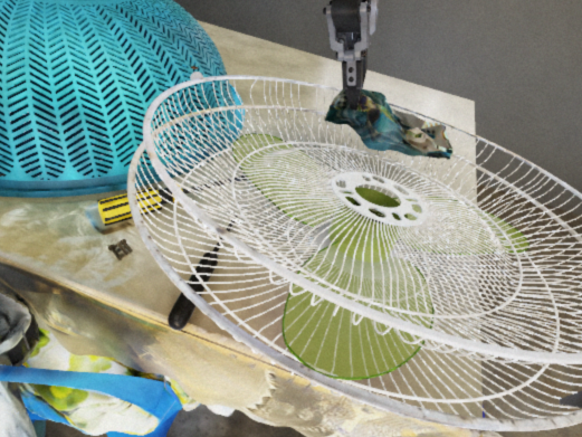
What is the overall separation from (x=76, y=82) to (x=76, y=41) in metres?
0.040

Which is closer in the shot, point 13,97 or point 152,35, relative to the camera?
point 13,97

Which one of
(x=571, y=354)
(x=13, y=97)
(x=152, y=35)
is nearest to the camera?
(x=571, y=354)

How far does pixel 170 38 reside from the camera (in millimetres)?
447

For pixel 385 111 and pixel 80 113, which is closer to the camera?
pixel 80 113

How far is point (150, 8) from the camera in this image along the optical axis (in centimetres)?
46.0

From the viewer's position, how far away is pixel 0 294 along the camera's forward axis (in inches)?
13.14

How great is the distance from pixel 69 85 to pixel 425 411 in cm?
40.6

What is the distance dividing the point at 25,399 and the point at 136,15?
48.1 centimetres

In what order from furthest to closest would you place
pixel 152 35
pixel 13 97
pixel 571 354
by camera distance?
pixel 152 35 > pixel 13 97 > pixel 571 354

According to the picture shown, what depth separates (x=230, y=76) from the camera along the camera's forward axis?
1.389 feet

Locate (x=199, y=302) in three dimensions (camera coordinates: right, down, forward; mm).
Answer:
(-47, 44, 187)

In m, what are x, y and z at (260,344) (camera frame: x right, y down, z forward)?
(-0.015, 0.062, 0.173)

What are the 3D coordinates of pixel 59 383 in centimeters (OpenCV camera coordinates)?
(-17.6, 12.7, 27.1)

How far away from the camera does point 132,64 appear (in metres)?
0.405

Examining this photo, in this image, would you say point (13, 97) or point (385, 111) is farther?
point (385, 111)

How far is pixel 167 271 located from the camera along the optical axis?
20.0cm

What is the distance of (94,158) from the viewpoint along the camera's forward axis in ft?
1.278

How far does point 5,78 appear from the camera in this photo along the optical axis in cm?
35.0

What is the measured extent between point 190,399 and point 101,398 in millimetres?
104

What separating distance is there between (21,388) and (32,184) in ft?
0.872

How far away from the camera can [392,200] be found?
1.246ft

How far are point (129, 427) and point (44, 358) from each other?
0.453 ft
